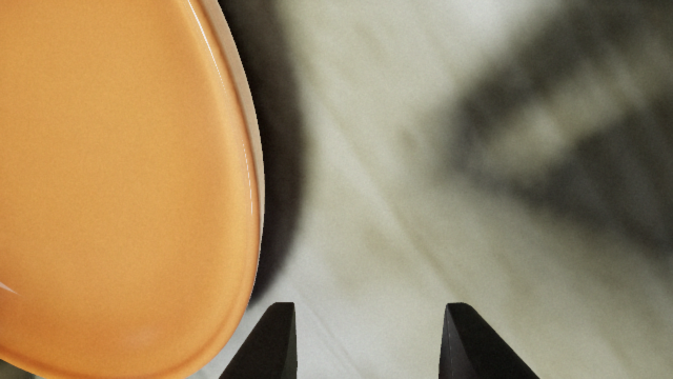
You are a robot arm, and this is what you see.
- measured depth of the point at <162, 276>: 169 mm
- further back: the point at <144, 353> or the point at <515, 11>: The point at <144, 353>
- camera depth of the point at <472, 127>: 120 mm
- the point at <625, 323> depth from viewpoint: 127 mm
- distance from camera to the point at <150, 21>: 132 mm
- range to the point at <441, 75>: 118 mm
